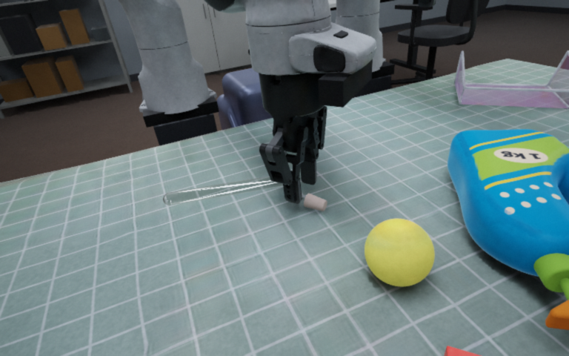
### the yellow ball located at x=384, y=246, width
I'd estimate 6.5 centimetres.

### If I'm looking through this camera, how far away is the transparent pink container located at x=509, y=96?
Around 66.6 centimetres.

